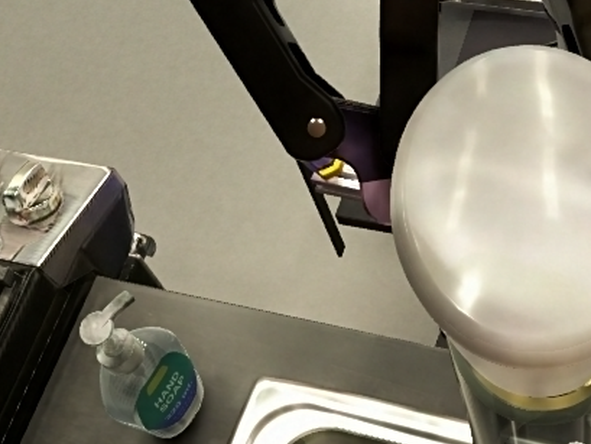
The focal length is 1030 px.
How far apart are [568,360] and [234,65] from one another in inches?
3.73

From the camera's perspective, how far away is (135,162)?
216.7 cm

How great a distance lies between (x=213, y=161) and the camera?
211.8 cm

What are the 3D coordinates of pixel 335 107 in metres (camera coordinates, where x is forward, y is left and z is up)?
(0.218, -0.009, 0.024)

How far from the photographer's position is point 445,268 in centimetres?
17.9

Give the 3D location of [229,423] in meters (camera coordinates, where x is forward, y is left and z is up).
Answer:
(0.860, 0.056, -0.169)

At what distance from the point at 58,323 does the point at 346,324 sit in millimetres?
964

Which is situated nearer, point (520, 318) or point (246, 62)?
point (520, 318)

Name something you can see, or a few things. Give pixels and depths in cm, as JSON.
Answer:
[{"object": "clear hand soap bottle", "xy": [161, 373], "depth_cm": 80.0}, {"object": "shampoo bottle", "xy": [486, 217], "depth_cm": 18.0}]

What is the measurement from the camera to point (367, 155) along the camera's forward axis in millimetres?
222

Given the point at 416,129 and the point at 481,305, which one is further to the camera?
the point at 416,129

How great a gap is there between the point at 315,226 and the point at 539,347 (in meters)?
1.806

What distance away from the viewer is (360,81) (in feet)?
6.984

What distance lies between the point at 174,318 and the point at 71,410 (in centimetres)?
11.9

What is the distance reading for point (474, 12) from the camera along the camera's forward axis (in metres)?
1.123

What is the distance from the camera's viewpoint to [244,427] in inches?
33.30

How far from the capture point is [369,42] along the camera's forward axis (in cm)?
217.6
